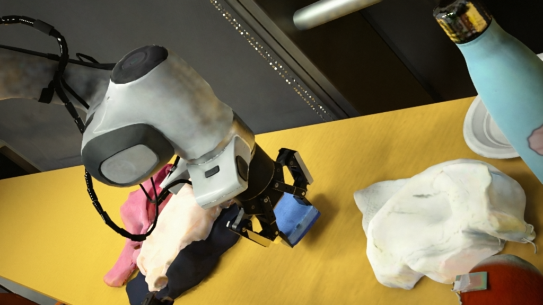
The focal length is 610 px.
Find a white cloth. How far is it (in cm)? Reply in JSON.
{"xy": [459, 193], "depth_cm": 64.8}
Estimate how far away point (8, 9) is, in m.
1.50
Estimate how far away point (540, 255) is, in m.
0.61
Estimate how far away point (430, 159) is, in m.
0.83
